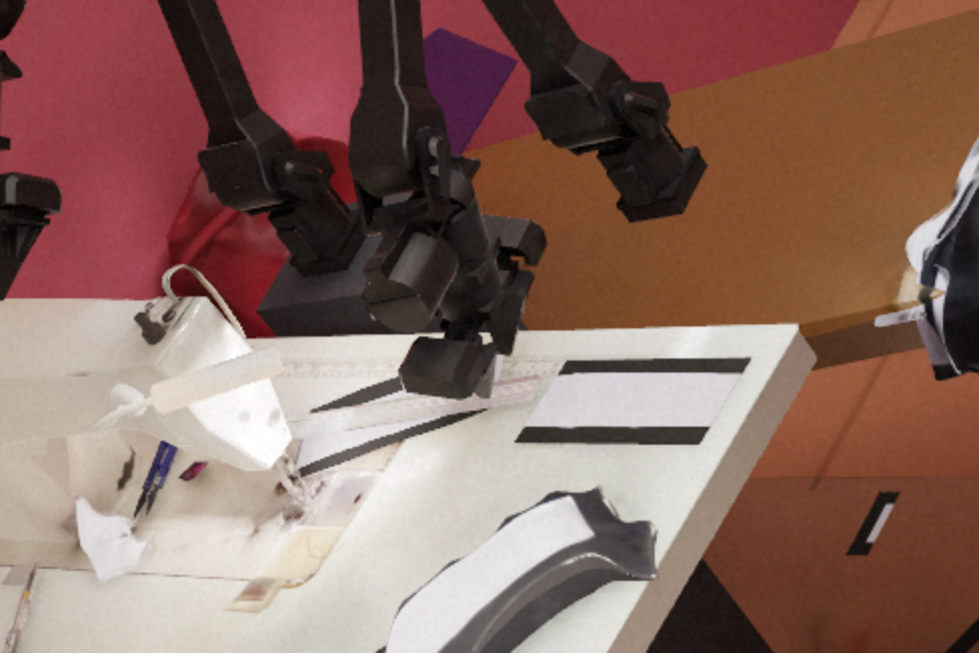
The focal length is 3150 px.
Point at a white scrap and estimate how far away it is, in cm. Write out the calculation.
Pixel: (111, 541)
Endpoints: (81, 546), (129, 519)
Size in pixels = √((129 − 81)² + (546 − 519)²) = 55 px
Physical size ≈ 5.0 cm
Distance from the camera = focal length × physical size ÷ size in pixels = 3150 × 5.0 ÷ 55 = 286.4 cm
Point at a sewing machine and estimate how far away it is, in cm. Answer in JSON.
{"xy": [33, 421], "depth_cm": 274.4}
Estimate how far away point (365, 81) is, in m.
2.489
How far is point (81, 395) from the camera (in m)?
2.661
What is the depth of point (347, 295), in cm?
294.7
